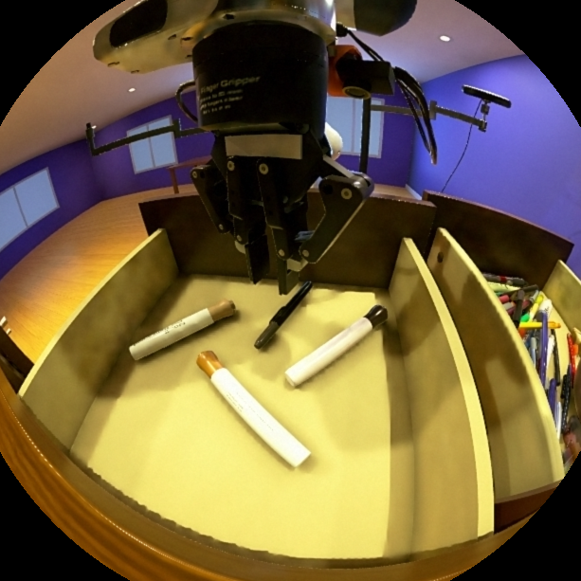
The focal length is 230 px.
<question>Could you check which is nearer to the camera, the black pen at <293, 303> or the white marker at <228, 387>?</question>
<answer>The white marker</answer>
<question>Tell me how far into the scene point <194, 405> sits, measured from the camera. Round it. Write numbers in words.</question>
<answer>Sixteen centimetres</answer>
<question>Compute the depth of point <291, 474> in camera coordinates. Round it. Write numbers in words.</question>
<answer>Twelve centimetres</answer>
<question>how far apart point <313, 277> and the black pen at <293, 303>
Round it. Write numbers in words.</question>
<answer>Five centimetres</answer>
<question>How far is point <248, 248> from where the picture was taken? Round it. Write numbers in words.</question>
<answer>Seventeen centimetres</answer>
<question>In the actual world, point <489, 217> is how far from the white marker at <228, 387>? Round it. Write numbers in words.</question>
<answer>Thirty-five centimetres</answer>
<question>Distance of point <224, 502> from the lens? Round it. Write numbers in words.</question>
<answer>Ten centimetres</answer>
